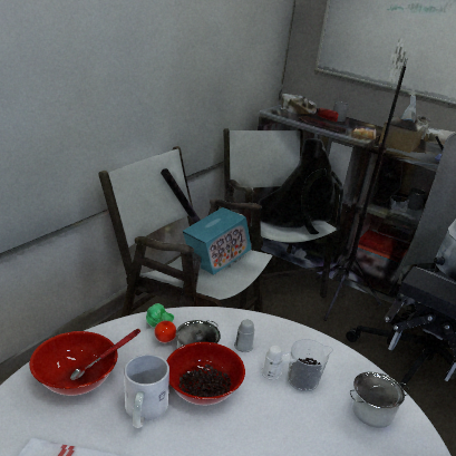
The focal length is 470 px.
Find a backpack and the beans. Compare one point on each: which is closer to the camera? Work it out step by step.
Backpack: at (289, 210), depth: about 237.0 cm
Beans: at (214, 381), depth: about 98.5 cm
Comparison: 98.5 < 237.0
Closer: beans
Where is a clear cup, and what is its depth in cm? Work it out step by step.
Location: (301, 380)
Opposite edges: (290, 385), (310, 339)
Size in the image = sqrt((310 - 290)^2 + (385 - 339)^2) = 50 px
Physical size: about 10.7 cm
Distance from the camera = focal length * physical size / size in the image = 470 * 10.7 / 50 = 100.6 cm
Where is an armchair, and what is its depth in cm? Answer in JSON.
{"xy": [145, 212], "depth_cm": 195.1}
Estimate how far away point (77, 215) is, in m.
1.833
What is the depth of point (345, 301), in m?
2.652
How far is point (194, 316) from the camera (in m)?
1.179
